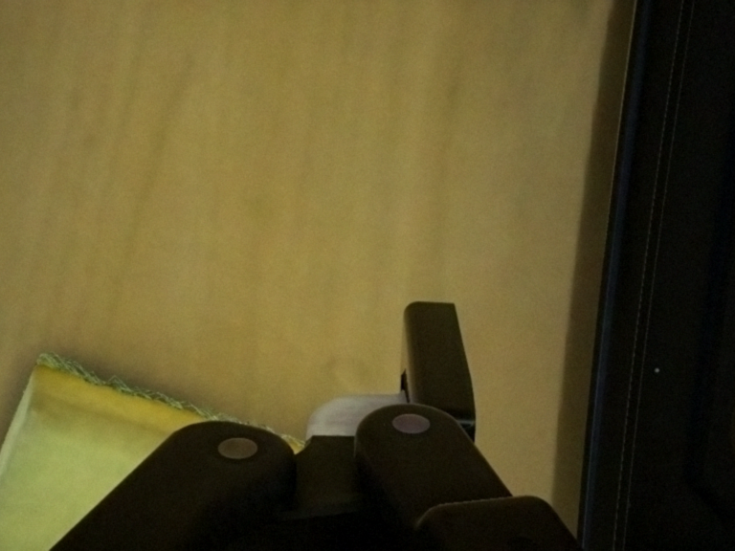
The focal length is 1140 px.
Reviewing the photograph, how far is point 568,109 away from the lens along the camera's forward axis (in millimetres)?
224

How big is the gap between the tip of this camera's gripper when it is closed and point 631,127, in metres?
0.038

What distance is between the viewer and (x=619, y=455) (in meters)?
0.202

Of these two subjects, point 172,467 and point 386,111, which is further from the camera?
point 386,111

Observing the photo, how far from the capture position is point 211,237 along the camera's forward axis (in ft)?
0.709

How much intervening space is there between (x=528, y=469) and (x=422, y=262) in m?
0.057

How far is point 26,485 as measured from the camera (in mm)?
199

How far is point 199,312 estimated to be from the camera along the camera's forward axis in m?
0.221

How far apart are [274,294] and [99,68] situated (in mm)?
54

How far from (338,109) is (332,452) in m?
0.099

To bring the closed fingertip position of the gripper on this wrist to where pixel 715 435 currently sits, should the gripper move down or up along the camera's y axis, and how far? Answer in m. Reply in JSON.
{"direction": "down", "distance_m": 0.023}

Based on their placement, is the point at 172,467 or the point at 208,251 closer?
the point at 172,467

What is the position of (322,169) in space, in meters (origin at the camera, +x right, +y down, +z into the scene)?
(-0.008, -0.020, 0.216)

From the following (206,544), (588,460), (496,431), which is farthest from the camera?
(496,431)

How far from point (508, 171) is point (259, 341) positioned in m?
0.059

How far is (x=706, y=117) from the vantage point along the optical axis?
229mm

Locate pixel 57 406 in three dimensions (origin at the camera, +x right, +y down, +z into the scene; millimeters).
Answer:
(-54, 23, 199)

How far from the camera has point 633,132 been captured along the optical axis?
0.591 ft

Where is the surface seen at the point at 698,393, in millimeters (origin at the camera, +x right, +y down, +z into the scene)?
(73, 26, 251)

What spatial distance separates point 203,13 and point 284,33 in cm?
1.5

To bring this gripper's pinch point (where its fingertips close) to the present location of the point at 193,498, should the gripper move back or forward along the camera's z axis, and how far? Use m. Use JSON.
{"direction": "back", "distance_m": 0.063}

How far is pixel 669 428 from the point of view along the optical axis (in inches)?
10.01

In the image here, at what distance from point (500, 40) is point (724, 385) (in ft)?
0.307

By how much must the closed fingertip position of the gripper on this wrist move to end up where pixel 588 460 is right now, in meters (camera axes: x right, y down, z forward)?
(0.006, 0.020, 0.031)

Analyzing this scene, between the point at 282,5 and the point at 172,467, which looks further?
the point at 282,5

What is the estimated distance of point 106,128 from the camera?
0.204m

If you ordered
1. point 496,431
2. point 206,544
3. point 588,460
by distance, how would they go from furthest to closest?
point 496,431 > point 588,460 > point 206,544
